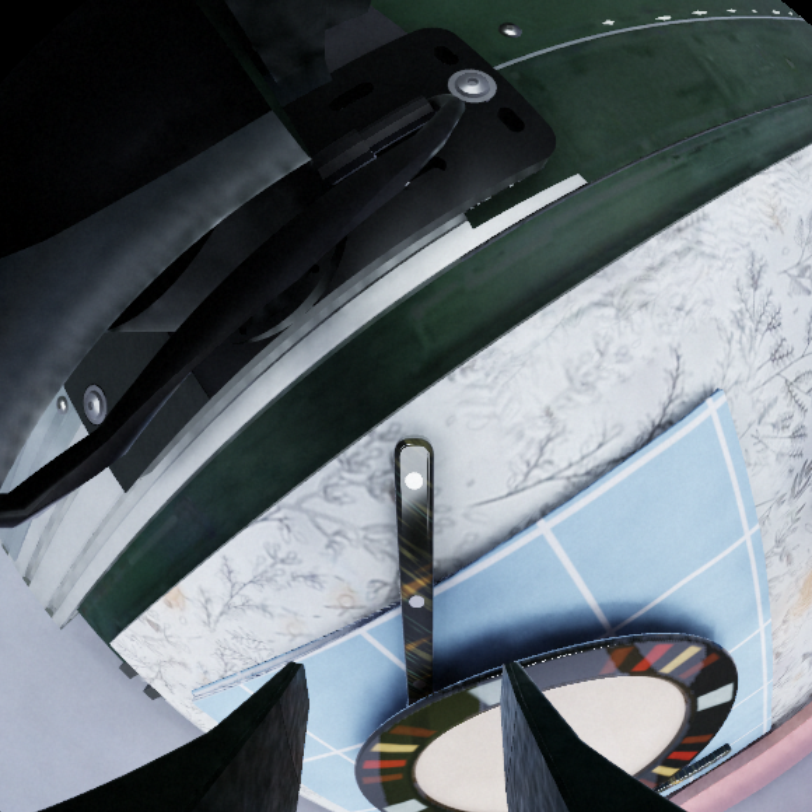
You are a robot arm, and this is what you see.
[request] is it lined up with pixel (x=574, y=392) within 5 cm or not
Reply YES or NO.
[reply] NO
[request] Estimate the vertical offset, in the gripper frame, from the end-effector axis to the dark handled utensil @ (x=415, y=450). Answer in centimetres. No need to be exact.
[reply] up by 6 cm
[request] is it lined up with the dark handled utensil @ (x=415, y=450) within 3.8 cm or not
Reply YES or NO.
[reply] NO
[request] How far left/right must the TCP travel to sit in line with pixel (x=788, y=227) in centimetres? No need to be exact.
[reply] right by 17 cm
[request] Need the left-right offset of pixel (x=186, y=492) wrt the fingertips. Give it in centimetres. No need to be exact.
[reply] left by 10 cm
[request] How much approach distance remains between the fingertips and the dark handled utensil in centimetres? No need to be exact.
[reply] about 5 cm
